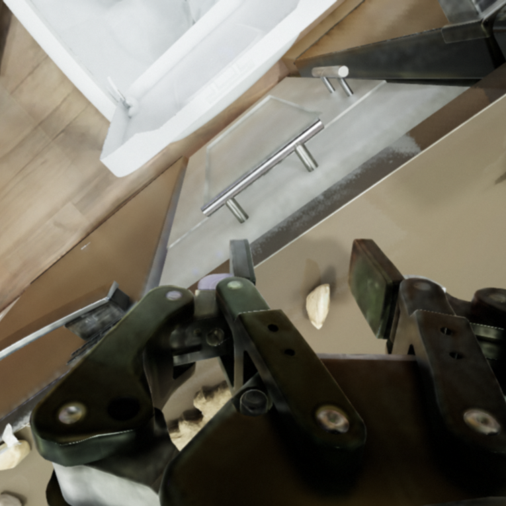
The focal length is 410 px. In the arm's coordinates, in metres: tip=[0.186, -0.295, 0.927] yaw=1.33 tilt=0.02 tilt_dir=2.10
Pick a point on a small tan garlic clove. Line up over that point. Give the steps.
Small tan garlic clove: pixel (316, 310)
Going straight down, the gripper lands at: (225, 101)
Error right in the picture ≈ 0.029 m
Error up in the picture ≈ -0.063 m
Picture right, in the arm's axes = (cos(yaw), sin(yaw)) = (cos(1.33), sin(1.33)) = (0.238, 0.971)
Picture up, in the arm's axes = (-sin(yaw), cos(yaw)) = (-0.971, 0.238)
Move = error right × picture right + error up × picture up = 0.029 × (0.238, 0.971) + (-0.063) × (-0.971, 0.238) = (0.068, 0.013) m
New position = tip + move = (0.186, -0.295) + (0.068, 0.013) = (0.254, -0.282) m
Distance to move = √(0.068² + 0.013²) = 0.069 m
Lined up to begin with (within 0.02 m)? 0.069 ≥ 0.02, so no
